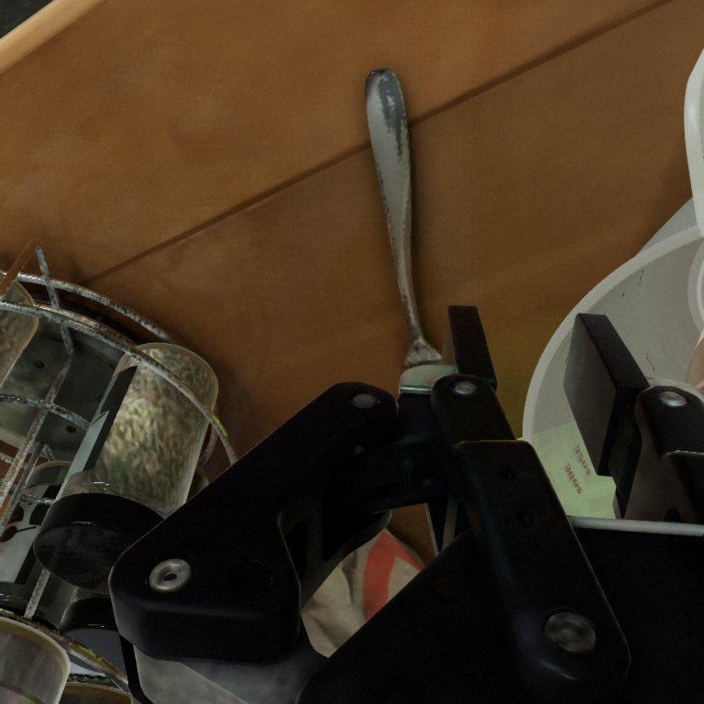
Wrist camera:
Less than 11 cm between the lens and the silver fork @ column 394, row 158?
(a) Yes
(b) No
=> b
